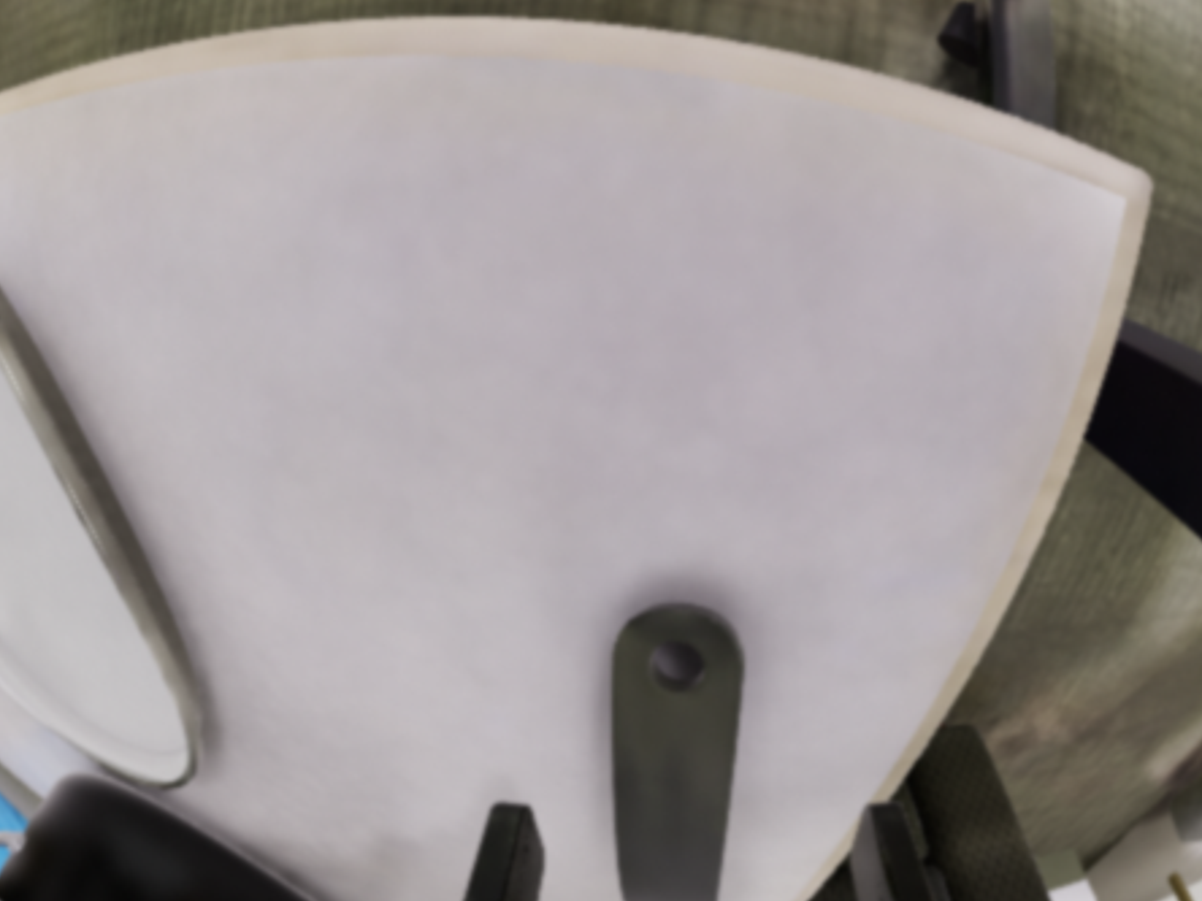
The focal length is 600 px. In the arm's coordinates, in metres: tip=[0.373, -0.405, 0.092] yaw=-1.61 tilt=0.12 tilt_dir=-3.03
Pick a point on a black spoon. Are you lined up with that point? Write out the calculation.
Black spoon: at (664, 880)
Going straight down, the gripper lands at: (695, 785)
Offset right in the picture: about -0.008 m
Offset up in the picture: about -0.038 m
Picture right, in the arm's axes = (cos(yaw), sin(yaw)) = (cos(-1.61), sin(-1.61)) = (-0.039, -0.999)
Picture up, in the arm's axes = (-sin(yaw), cos(yaw)) = (0.999, -0.039)
Move = offset right * picture right + offset up * picture up = -0.008 * (-0.039, -0.999) + (-0.038) * (0.999, -0.039) = (-0.038, 0.009) m
Target = tip + move = (0.373, -0.405) + (-0.038, 0.009) = (0.335, -0.396) m
Distance to move = sqrt((-0.038)^2 + 0.009^2) = 0.039 m
Lined up (within 0.02 m)? 0.039 >= 0.02, so no
